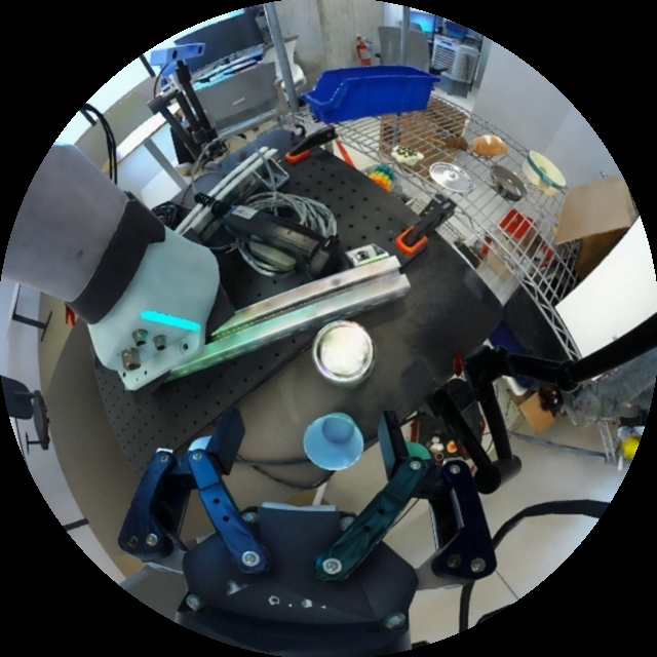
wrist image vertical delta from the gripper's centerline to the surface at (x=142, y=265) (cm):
up: 10
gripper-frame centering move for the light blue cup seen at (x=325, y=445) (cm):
right: 1, then down: 10
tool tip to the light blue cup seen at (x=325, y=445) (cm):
11
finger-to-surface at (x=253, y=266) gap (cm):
21
